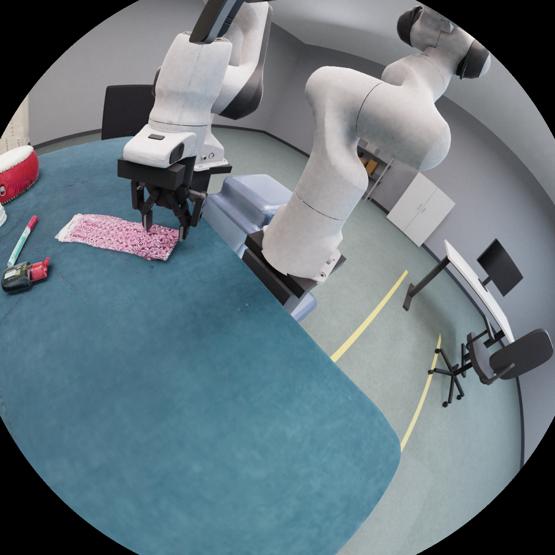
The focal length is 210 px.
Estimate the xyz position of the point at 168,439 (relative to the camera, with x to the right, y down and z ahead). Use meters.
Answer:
(-0.130, 0.193, 0.179)

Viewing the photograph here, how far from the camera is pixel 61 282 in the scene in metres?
0.226

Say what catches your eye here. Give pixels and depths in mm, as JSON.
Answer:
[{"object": "pink card", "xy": [160, 243], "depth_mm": 355}, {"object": "pink speckled strip", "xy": [102, 229], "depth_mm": 325}]

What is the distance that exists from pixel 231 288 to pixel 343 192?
0.246 m

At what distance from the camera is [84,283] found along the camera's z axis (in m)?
0.249

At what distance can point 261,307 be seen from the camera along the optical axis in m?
0.367

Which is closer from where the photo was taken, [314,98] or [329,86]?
[329,86]

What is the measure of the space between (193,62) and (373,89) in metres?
0.231

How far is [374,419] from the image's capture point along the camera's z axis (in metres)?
0.290

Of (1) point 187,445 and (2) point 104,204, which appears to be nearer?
(1) point 187,445

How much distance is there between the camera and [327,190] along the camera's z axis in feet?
0.994

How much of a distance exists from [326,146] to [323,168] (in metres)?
0.036

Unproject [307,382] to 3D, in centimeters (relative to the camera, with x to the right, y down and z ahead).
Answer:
(4.6, 16.3, 30.3)

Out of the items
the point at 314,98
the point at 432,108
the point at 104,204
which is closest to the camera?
the point at 432,108

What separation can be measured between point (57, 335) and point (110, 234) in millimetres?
222

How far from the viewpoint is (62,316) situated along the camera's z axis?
0.200 metres

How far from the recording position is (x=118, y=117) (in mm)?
918

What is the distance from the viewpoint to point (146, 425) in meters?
0.179
